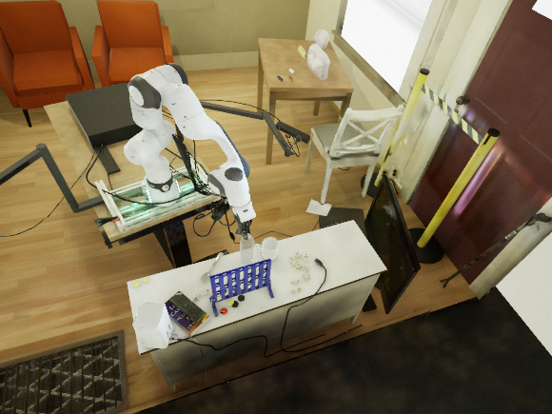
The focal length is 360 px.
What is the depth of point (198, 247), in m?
2.537
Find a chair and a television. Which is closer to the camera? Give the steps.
Chair: at (346, 151), depth ≈ 256.8 cm
Television: at (391, 231), depth ≈ 226.5 cm
Comparison: 226.5 < 256.8
Closer: television
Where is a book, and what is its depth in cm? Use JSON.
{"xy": [170, 307], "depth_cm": 153.7}
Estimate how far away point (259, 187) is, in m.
2.996
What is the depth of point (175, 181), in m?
1.738
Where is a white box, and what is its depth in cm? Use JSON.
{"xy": [150, 314], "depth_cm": 132.5}
